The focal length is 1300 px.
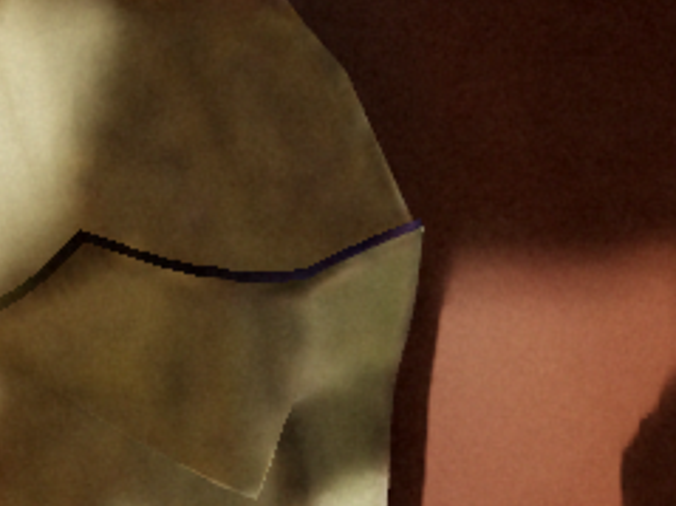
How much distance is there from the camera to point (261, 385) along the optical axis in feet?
0.366

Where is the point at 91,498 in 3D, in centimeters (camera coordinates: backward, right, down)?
(-12.2, -2.4, 2.3)

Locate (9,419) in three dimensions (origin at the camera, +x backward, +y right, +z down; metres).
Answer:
(-0.117, -0.030, 0.015)

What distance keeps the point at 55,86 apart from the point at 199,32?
0.013 metres

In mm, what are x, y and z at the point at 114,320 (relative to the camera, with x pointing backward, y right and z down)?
(-108, -19, 6)

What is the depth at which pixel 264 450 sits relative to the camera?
115 millimetres

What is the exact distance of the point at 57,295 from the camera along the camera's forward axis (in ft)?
0.355

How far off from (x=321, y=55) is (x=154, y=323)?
2.7cm

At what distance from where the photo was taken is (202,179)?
0.106 meters

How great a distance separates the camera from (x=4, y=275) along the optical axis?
10.9 cm

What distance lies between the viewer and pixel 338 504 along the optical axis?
13.9 centimetres

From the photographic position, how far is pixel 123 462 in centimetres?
12.0

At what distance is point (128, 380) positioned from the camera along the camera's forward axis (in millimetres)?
111

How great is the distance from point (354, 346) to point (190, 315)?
19 millimetres

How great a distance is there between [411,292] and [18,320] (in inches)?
1.37

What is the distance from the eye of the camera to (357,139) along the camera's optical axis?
0.111 m
